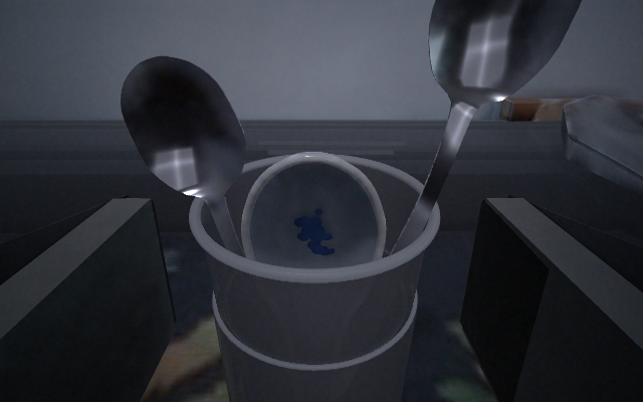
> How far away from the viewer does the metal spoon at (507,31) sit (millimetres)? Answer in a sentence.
The distance from the camera to the metal spoon at (507,31) is 102 millimetres.
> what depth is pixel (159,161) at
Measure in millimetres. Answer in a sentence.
Looking through the camera, pixel (159,161) is about 117 millimetres away.
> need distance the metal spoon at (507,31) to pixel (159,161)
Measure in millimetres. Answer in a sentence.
The straight-line distance between the metal spoon at (507,31) and pixel (159,161) is 107 millimetres.
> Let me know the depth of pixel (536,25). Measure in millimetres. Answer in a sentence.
Relative to the camera, pixel (536,25) sits at a depth of 99 millimetres.
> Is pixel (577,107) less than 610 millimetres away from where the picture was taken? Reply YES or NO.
YES
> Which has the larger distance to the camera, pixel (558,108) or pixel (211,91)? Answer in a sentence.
In terms of distance to the camera, between pixel (558,108) and pixel (211,91) the larger belongs to pixel (558,108).
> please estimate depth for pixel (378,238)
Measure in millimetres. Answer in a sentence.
From where the picture was taken, pixel (378,238) is about 108 millimetres away.
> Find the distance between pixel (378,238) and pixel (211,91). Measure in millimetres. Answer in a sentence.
The real-world distance between pixel (378,238) and pixel (211,91) is approximately 63 millimetres.
